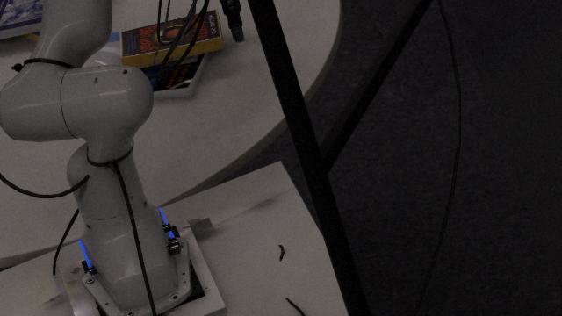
- Along the viewing direction, how far away is the surface at (18, 68)? In m, please.
- Depth: 3.38 m.
- I wonder if the surface at (153, 20) is further away from the camera than the surface at (25, 309). Return a boolean.
- True
- Please report the distance between the lens and the surface at (91, 64). In m, please.
- Its depth is about 4.20 m.
- Let me know the depth of the surface at (105, 94). In m, please.
- Estimated at 3.28 m.
